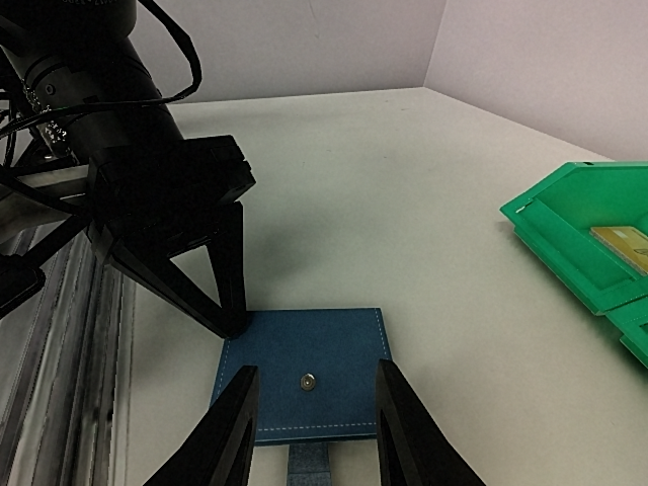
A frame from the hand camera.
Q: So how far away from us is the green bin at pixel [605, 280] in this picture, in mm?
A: 190 millimetres.
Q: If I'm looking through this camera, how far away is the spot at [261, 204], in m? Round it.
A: 0.30 metres.
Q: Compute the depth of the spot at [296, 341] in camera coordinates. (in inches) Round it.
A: 7 inches.
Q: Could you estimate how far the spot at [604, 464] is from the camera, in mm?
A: 143 millimetres.
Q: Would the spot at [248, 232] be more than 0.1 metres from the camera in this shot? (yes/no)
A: Yes.
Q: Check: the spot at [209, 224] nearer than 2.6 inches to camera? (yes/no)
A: No.
